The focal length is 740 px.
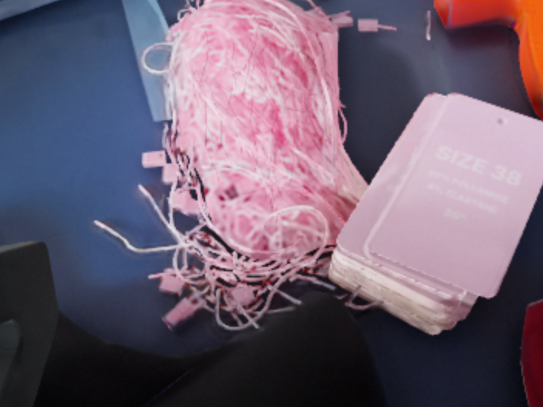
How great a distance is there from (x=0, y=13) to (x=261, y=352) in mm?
246

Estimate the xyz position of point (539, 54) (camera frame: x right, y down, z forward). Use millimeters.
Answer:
(120, -67, 327)

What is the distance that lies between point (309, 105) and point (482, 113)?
0.072 meters

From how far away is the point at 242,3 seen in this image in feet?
1.168

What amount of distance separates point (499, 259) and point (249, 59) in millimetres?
135

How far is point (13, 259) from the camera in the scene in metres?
0.106

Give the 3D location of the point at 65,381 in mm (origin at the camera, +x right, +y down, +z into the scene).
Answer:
(-69, 60, 252)

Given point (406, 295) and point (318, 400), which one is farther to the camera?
point (406, 295)

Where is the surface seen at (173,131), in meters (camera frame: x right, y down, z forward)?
(-0.042, -0.031, 0.323)

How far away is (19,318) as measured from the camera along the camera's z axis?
4.24 inches

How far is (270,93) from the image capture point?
306 millimetres

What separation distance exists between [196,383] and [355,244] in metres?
0.072

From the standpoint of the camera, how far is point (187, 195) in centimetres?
31.1

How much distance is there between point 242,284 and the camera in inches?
11.07

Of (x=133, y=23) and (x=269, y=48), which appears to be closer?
(x=269, y=48)

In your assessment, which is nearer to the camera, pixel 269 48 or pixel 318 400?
pixel 318 400

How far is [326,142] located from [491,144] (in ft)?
0.222

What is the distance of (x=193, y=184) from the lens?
0.307m

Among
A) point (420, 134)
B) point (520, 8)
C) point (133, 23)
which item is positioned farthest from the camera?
point (133, 23)

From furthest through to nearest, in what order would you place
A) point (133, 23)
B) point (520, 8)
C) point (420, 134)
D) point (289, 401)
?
point (133, 23) > point (520, 8) > point (420, 134) > point (289, 401)

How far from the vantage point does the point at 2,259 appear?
0.102m

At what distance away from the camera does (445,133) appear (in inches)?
11.26

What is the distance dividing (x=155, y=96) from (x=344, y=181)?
0.106 metres
